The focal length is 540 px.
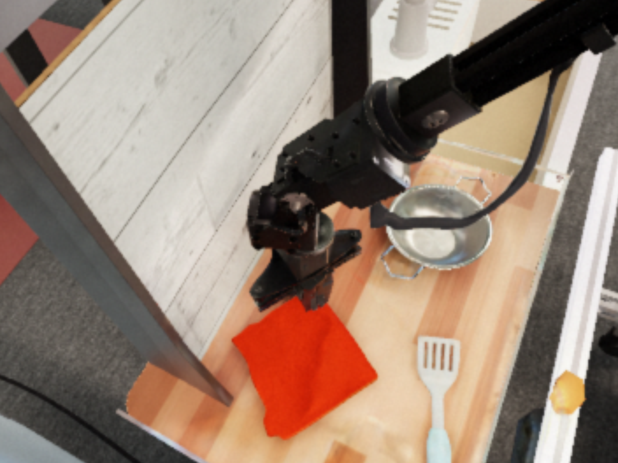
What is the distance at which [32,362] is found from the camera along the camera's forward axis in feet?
3.419

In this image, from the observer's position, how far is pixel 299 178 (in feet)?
0.999

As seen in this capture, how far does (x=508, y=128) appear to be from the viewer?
753mm

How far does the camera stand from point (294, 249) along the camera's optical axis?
364 mm

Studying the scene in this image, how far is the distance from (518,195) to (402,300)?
0.172m

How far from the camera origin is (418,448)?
17.82 inches

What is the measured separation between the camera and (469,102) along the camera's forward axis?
0.256 m

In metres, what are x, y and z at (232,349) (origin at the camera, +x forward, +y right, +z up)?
(0.500, -0.075, -0.110)

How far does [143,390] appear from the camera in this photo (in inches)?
18.99

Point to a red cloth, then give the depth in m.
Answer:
(288,339), 0.495 m

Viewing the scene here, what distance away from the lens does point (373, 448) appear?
453mm

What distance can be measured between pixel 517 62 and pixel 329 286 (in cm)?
24.8

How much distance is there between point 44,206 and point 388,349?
338 millimetres

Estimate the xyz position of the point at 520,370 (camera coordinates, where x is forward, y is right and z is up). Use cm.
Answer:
(100.9, 36.2, -24.3)
